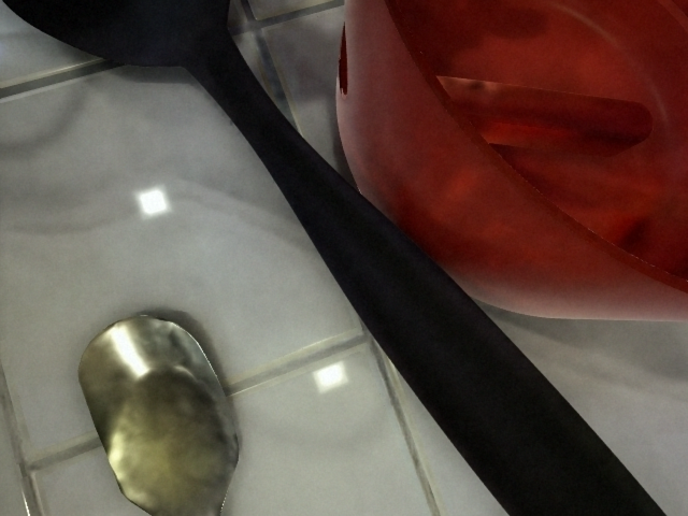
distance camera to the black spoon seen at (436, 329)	3.0 inches
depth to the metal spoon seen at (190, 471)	3.9 inches
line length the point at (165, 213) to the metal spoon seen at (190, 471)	3.0 inches
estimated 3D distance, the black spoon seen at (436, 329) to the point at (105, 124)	4.7 inches
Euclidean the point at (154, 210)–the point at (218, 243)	0.9 inches
